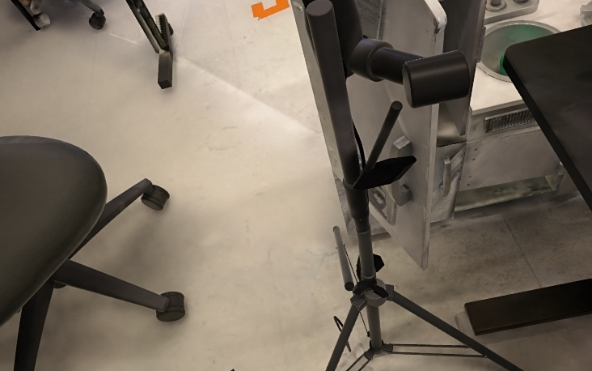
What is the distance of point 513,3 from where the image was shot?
849 millimetres

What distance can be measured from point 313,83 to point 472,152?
389mm

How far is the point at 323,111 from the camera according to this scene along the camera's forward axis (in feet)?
2.240

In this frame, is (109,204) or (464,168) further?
(109,204)

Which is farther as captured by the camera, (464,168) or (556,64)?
(464,168)

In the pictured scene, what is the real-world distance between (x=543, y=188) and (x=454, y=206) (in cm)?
22.9

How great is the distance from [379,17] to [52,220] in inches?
26.05

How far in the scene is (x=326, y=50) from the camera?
0.973ft

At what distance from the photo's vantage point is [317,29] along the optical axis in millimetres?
283

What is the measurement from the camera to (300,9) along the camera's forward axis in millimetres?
529

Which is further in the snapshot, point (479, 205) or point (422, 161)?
point (479, 205)

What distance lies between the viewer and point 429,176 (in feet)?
1.595

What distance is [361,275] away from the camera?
624 mm

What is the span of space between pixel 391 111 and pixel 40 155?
80.1cm

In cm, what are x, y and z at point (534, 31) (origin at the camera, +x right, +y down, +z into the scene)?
(45.6, -29.4, 83.1)

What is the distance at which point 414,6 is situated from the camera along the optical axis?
334 mm

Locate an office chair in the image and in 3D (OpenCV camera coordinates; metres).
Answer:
[69, 201], at (-0.406, 0.028, 0.781)

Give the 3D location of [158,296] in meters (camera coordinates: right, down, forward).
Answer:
(-0.340, 0.274, 1.076)
